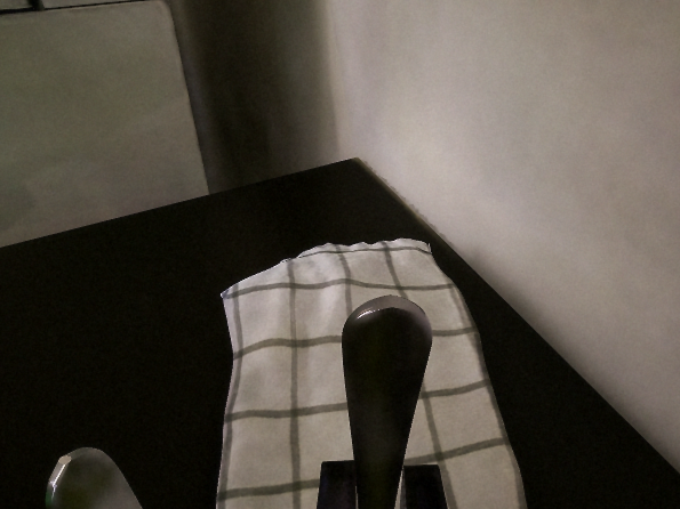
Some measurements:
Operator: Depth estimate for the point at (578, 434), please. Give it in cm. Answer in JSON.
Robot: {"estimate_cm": 27.1}
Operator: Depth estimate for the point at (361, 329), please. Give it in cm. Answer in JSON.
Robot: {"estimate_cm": 7.4}
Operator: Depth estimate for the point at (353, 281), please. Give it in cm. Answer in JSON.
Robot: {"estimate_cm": 31.0}
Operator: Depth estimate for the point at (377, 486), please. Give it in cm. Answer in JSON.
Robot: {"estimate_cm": 9.7}
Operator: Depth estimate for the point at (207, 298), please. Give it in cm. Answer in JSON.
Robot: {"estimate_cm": 35.0}
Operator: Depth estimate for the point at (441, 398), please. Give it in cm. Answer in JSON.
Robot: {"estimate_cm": 26.4}
